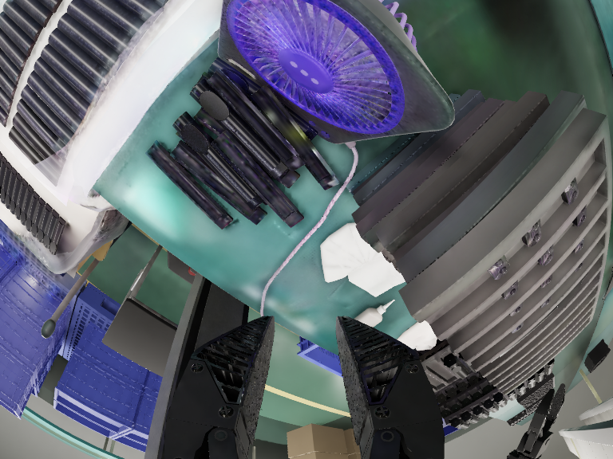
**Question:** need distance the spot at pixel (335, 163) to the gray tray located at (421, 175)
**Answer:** Looks like 115 mm.

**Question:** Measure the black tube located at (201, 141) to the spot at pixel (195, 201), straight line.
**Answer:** 74 mm

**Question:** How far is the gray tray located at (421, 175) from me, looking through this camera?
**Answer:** It's about 202 mm away.

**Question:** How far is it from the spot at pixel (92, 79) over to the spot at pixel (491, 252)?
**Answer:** I get 388 mm.

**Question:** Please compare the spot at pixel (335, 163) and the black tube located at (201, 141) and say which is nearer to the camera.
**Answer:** It looks like the black tube located at (201, 141) is nearer.

